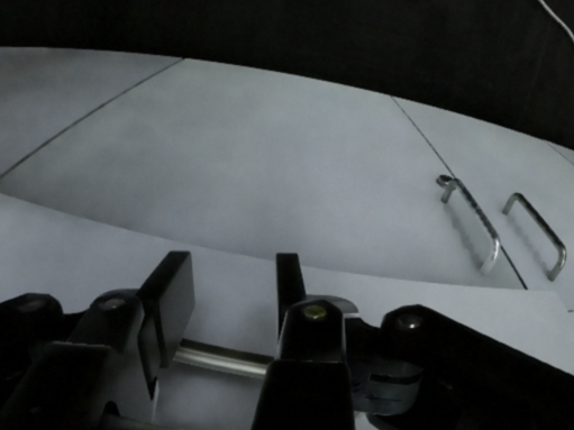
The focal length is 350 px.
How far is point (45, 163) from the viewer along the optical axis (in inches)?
9.58

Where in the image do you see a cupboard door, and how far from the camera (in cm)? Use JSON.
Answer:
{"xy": [552, 239], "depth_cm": 24.1}

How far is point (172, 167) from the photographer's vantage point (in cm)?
27.8

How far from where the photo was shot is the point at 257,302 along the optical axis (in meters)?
0.15

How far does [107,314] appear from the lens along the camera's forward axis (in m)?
0.06

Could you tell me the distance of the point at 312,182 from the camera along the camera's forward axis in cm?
30.1

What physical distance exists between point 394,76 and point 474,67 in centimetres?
20.9

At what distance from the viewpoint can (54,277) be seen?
0.444 ft

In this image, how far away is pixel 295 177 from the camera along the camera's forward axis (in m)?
0.30

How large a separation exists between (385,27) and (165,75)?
0.49 meters

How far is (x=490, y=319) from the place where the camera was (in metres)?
0.16

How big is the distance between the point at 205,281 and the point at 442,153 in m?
0.39

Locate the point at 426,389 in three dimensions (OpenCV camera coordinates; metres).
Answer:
(0.031, 0.040, 0.068)

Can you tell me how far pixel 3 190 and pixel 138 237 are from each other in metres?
0.14

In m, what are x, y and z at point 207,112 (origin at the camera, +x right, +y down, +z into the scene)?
(-0.095, -0.121, 0.394)

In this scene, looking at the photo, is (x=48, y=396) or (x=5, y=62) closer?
(x=48, y=396)

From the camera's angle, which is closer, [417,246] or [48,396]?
[48,396]

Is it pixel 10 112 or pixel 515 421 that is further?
pixel 10 112
